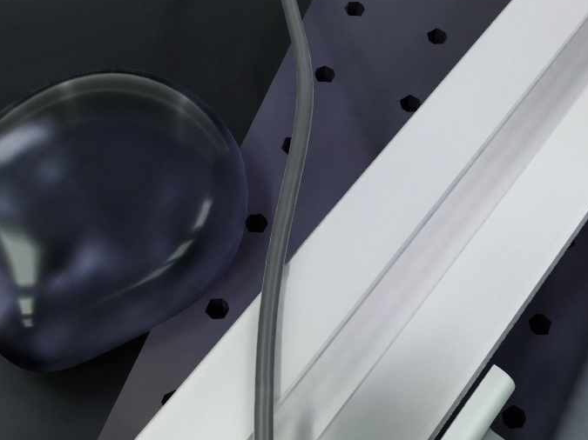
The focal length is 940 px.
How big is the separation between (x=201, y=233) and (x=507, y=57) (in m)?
0.083

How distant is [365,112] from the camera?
0.855 feet

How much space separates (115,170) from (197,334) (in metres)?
0.044

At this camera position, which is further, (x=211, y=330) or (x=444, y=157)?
(x=211, y=330)

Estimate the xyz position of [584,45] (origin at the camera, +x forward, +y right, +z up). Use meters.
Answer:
(0.240, 0.074, 0.045)

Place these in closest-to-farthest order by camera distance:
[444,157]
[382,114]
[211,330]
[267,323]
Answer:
[267,323] < [444,157] < [211,330] < [382,114]

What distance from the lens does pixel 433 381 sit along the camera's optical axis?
186 millimetres

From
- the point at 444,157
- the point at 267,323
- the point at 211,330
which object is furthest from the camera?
the point at 211,330

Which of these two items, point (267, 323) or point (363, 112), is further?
point (363, 112)

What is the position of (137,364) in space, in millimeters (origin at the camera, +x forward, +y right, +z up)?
(225, -37, -34)

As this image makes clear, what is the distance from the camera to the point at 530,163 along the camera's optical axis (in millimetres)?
209

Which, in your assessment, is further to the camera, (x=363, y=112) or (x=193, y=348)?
(x=363, y=112)

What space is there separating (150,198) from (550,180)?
0.091 meters

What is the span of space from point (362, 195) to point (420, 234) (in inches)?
0.72

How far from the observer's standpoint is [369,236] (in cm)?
20.0

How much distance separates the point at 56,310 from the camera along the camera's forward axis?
21.1cm

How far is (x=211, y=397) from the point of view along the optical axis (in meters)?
0.183

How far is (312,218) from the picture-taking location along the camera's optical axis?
9.64 inches

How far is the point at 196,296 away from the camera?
23.0 cm

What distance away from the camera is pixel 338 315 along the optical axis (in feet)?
0.628

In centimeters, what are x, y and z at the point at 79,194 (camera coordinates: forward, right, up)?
(22.1, -4.9, 0.6)

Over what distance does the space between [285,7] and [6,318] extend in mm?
101
